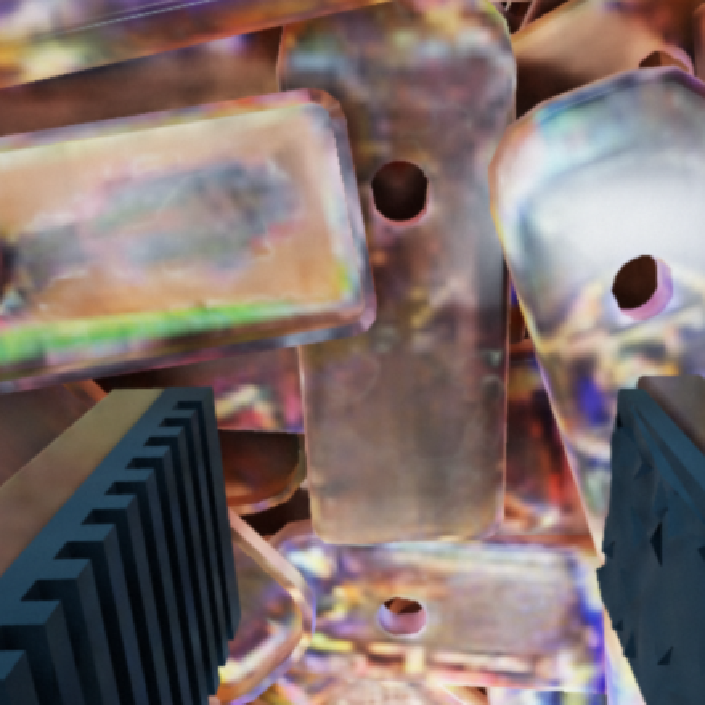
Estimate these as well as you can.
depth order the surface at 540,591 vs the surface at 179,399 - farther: the surface at 540,591
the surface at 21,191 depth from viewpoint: 8.5 cm
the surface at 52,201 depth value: 8.5 cm
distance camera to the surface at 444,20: 8.2 cm
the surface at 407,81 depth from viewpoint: 8.3 cm
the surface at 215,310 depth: 8.8 cm
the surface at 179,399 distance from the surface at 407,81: 3.9 cm
